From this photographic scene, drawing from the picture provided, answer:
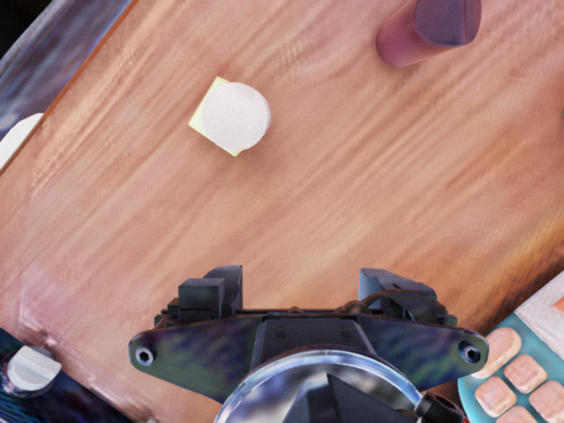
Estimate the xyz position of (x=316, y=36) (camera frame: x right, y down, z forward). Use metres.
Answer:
(0.020, -0.098, 0.210)

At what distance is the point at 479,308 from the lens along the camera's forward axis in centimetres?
25.4

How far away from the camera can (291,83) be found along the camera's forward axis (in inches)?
8.53

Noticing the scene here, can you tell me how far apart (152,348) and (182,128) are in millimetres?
150

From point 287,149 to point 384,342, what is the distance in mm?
144

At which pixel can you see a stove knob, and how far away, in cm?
[24, 367], 24.2 cm

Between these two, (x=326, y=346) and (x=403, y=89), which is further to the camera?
(x=403, y=89)

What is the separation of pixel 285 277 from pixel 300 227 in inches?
1.43

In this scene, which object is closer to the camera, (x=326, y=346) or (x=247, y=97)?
(x=326, y=346)

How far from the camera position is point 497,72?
0.214 m

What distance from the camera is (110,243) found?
0.244 metres

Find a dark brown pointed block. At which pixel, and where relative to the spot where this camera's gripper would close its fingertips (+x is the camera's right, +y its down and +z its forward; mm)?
(425, 25), offset (47, -108, -27)

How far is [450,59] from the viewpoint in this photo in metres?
0.212

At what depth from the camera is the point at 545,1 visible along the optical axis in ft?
0.669

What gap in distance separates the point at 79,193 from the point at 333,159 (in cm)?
16.0

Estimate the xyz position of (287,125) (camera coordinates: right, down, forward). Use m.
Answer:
(0.003, -0.051, 0.223)

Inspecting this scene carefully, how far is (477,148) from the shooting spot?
0.225 m

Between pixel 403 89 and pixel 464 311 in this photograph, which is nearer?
pixel 403 89

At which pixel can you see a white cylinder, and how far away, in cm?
[222, 121], 16.3 cm

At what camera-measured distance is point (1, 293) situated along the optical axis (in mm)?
255
